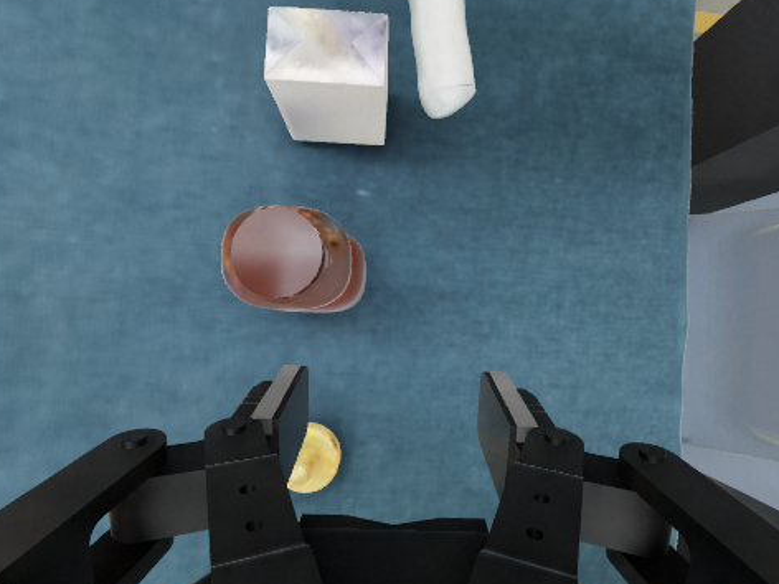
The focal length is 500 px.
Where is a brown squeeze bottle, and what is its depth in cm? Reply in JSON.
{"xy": [301, 240], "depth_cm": 20.2}
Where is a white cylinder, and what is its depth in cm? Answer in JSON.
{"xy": [431, 47], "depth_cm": 19.8}
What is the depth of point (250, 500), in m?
0.077
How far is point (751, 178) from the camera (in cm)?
55.0
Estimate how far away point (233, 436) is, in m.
0.105
